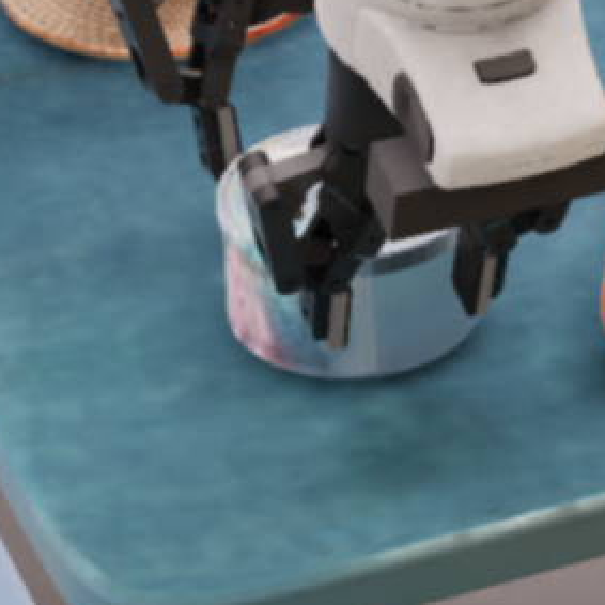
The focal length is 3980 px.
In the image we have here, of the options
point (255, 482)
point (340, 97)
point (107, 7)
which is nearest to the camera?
point (340, 97)

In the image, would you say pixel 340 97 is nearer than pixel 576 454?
Yes

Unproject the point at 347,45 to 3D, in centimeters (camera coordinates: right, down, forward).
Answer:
(1.6, -9.0, 139.2)

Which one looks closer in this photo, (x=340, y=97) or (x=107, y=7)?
(x=340, y=97)

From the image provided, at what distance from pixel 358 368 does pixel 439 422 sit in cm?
4.2

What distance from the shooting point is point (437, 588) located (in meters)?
1.50

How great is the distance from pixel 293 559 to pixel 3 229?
270 millimetres

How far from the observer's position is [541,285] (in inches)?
64.17

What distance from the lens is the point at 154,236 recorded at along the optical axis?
1678 millimetres

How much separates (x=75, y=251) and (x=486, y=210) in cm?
32.6

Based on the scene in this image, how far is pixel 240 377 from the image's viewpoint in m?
1.59

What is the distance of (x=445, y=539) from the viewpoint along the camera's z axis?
1.49m

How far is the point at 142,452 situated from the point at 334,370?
0.280ft

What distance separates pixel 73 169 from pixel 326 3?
352 mm

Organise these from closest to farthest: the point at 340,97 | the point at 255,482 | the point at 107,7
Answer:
the point at 340,97, the point at 255,482, the point at 107,7

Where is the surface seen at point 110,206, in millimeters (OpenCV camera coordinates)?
(-82, -41, 1700)

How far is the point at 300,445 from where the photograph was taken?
60.83 inches

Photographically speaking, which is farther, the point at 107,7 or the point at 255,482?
the point at 107,7

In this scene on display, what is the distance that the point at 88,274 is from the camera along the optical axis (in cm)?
165.6

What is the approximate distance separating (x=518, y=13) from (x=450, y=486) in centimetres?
22.7

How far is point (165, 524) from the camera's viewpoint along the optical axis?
1507 mm

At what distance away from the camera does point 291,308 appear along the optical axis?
156.5 cm

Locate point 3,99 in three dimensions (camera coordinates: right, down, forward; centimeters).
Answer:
(-13.4, -9.1, 178.0)
